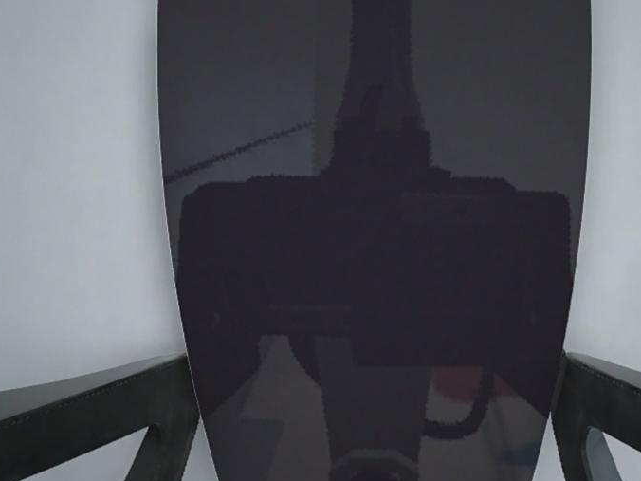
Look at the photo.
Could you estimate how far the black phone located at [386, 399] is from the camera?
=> 8.5 cm
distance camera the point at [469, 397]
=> 8.3 cm
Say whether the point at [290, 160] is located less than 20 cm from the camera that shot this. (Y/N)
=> Y
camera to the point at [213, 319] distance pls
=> 8.5 cm
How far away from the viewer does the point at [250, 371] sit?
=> 8.7 cm
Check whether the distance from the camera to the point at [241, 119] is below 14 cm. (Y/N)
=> Y
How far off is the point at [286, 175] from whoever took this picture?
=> 7.6 cm
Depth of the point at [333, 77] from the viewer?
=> 7.0 cm
